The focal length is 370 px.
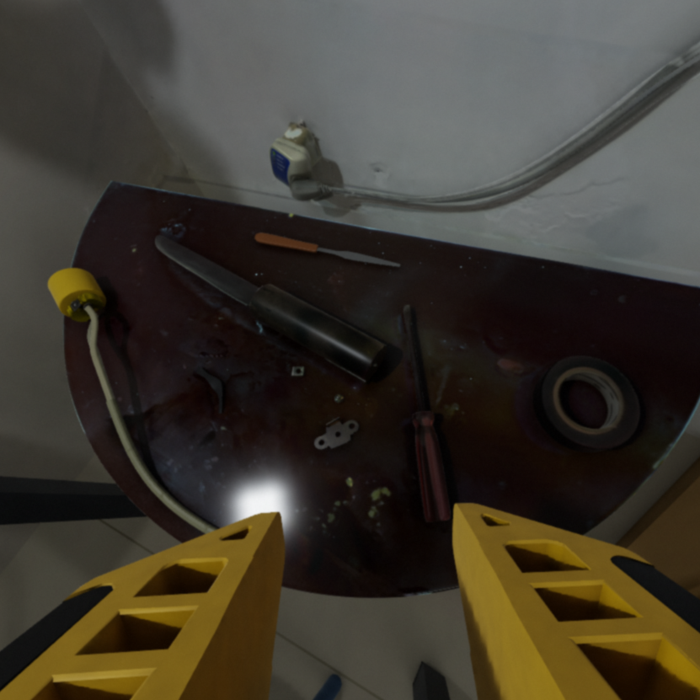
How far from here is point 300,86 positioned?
0.466 meters

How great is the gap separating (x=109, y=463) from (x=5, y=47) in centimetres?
56.8

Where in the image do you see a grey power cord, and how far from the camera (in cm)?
[307,192], 52.4 cm

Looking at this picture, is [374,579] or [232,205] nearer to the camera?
[374,579]

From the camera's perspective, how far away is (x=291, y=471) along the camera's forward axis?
10.27 inches

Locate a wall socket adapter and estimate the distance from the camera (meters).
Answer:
(288, 157), 0.490 meters

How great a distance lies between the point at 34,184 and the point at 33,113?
95 mm

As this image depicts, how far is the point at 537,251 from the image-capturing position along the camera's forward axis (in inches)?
20.04

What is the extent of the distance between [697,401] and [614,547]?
26.5 centimetres

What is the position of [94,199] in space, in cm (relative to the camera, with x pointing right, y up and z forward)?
(-42.8, 25.8, 66.0)

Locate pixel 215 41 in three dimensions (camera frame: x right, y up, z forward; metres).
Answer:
(-0.166, 0.389, 0.471)

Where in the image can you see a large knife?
[261,306]

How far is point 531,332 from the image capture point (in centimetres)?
27.4

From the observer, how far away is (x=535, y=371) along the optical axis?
26.2 cm

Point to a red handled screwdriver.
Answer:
(424, 426)

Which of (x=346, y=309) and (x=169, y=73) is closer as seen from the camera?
(x=346, y=309)

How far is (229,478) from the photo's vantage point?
0.265 m

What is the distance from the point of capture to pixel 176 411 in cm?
28.9

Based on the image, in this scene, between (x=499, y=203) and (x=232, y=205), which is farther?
(x=499, y=203)

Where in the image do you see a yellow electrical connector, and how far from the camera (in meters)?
(72, 280), 0.311 meters

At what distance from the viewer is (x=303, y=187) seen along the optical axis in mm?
518

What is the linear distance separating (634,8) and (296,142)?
14.84 inches
